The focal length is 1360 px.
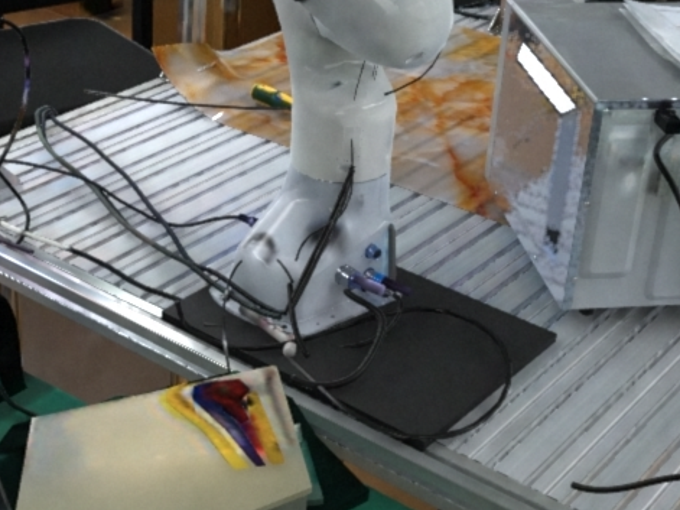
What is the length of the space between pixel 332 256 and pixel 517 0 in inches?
16.34

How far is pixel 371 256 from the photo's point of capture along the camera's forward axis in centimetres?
146.6

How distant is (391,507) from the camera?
127.0 centimetres

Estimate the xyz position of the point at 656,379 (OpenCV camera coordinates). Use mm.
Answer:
(328, 129, 1421)

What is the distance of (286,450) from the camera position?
1.19m

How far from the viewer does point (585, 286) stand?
4.827 feet

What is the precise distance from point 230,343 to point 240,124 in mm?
571

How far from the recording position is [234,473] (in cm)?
115.6

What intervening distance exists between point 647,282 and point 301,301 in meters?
0.38

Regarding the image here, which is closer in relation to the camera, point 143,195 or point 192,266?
point 192,266

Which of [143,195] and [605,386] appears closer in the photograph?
[605,386]

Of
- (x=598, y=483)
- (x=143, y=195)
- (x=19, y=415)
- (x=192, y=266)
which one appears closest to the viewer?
(x=598, y=483)

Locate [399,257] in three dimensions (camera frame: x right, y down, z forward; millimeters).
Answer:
(70, 3, 1608)

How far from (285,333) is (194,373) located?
10.6cm

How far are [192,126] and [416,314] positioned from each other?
560 millimetres

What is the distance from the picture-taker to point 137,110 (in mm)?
1940

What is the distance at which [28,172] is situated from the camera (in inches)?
68.64

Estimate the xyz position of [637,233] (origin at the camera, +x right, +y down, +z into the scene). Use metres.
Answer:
(0.315, -0.023, 1.448)

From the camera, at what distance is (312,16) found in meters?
1.38

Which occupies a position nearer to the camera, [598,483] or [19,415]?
[598,483]

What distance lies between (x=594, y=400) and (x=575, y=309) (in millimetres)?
176

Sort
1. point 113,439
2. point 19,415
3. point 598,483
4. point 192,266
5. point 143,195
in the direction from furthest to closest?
point 143,195
point 192,266
point 19,415
point 598,483
point 113,439

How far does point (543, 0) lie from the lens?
1622 millimetres
